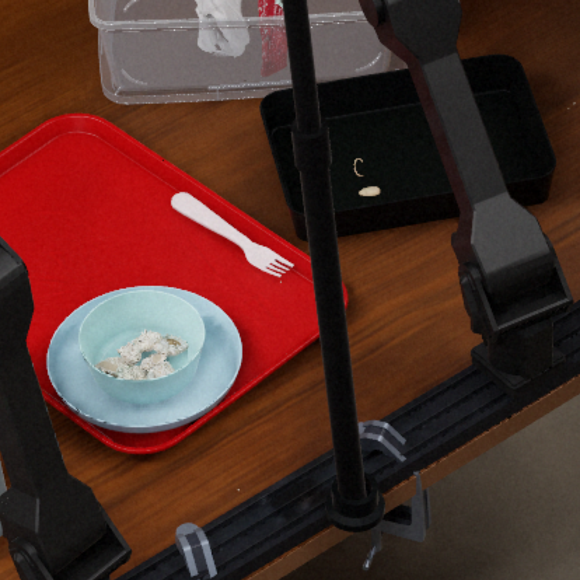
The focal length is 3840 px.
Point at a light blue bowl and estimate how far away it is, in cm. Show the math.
Location: (108, 327)
Opposite edges: (79, 347), (201, 347)
Size in pixels = 201 - 79 = 122 px
True size: about 11.5 cm
Distance = focal length * true size / size in pixels = 3840 * 11.5 / 122 = 362.0 cm
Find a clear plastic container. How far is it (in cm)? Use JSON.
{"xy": [240, 93], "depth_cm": 388.2}
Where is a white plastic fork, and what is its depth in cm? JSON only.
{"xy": [185, 206], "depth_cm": 377.8}
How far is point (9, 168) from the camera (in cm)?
384.1
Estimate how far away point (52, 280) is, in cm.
373.2
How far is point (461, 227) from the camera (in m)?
3.503
